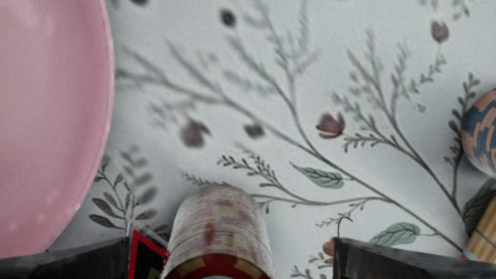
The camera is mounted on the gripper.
move needed by the fingertips to reach point <224, 123>, gripper frame

Looks like 0.2 centimeters to the left, 3.7 centimeters up and 4.8 centimeters forward.

If I want the fingers aimed exactly at point <395, 99>, how do I shift them without going forward?

That's 6.8 centimeters to the right and 4.7 centimeters up.

Project the fingertip-to-point <395, 99> vector onto the approach axis: how long is it?

4.9 centimeters or so.

